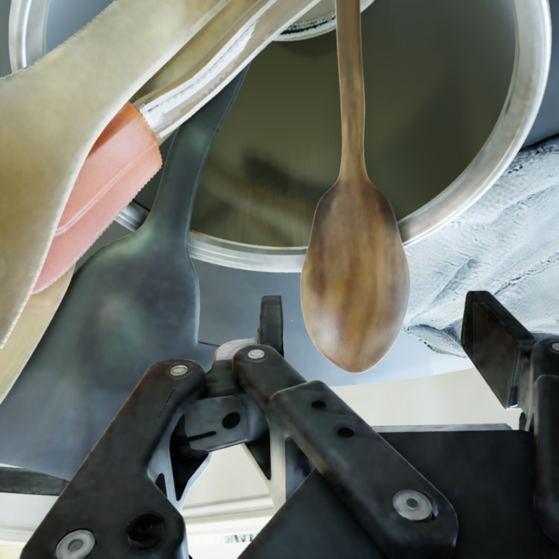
- Find the distance between the wooden spoon located at (358, 225) and the spot at pixel (482, 417).
- ~35.1 in
- distance from camera to the wooden spoon located at (358, 225)?
- ~7.0 in
- For the log: distance between the spot at pixel (360, 130) and the spot at pixel (145, 148)?
- ~3.1 in
- The spot at pixel (145, 148) is it farther from camera than the spot at pixel (557, 282)?
- no
- Tell me the distance between the spot at pixel (519, 18) and the spot at pixel (418, 416).
- ~39.7 in
- how much farther is the spot at pixel (482, 417) compared to the spot at pixel (360, 130)
- ~29.9 in
- So how far away from us is the spot at pixel (418, 416) in this picture?
- ~40.6 in
- Calculate the distance from the spot at pixel (557, 282) to the spot at pixel (525, 467).
- ~18.2 in
